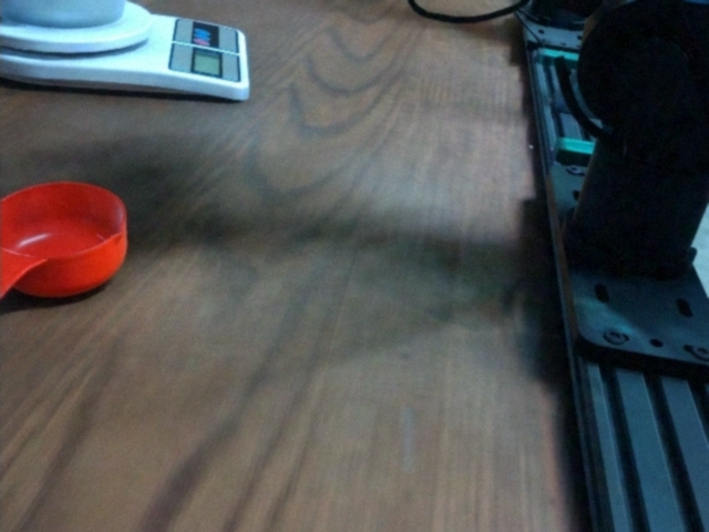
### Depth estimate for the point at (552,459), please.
0.324 m.

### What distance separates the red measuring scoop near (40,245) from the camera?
0.404 m.

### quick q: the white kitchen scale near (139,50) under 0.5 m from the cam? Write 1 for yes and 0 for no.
0

